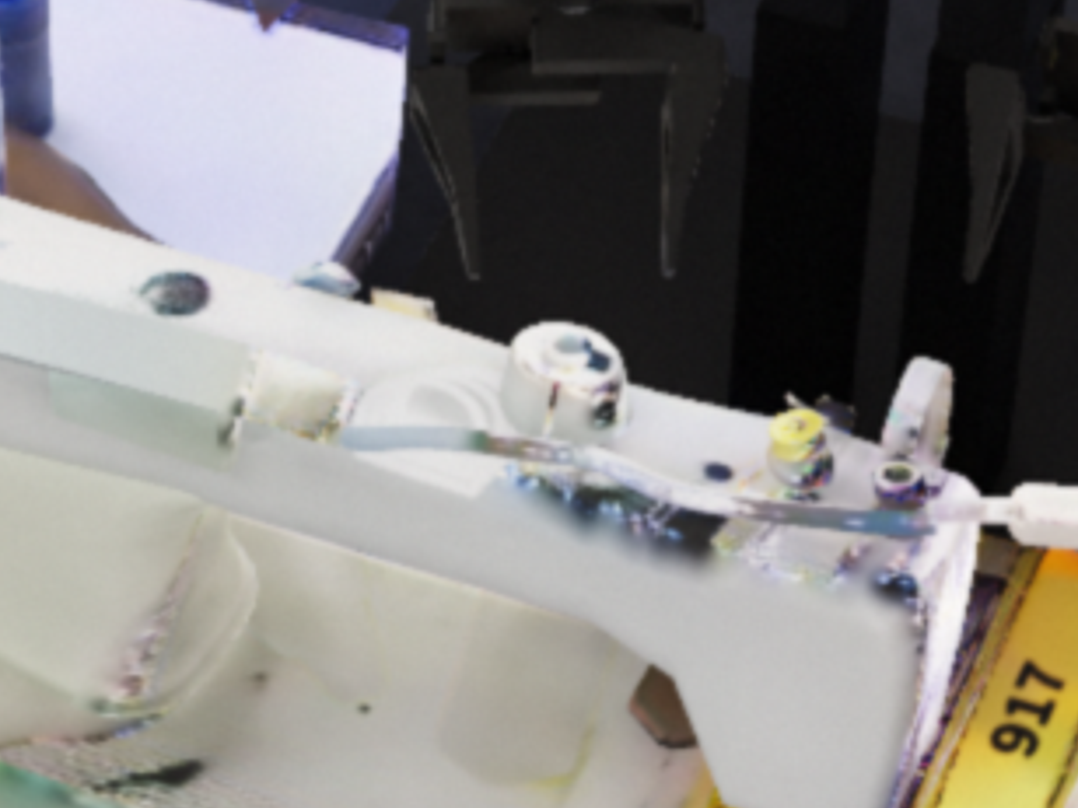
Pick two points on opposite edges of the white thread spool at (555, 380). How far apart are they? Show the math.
True span ≈ 4.7 cm
Endpoints: (504, 373), (629, 392)
Span in pixels = √((629 − 504)² + (392 − 373)²) = 126 px
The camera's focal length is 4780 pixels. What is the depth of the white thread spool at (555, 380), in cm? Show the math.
Depth = focal length × true span / span in pixels = 4780 × 4.7 / 126 = 178.3 cm
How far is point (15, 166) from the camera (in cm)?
253.9
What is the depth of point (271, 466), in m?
1.83
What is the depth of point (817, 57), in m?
2.51
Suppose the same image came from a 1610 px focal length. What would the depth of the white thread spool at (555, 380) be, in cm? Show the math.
Depth = focal length × true span / span in pixels = 1610 × 4.7 / 126 = 60.1 cm
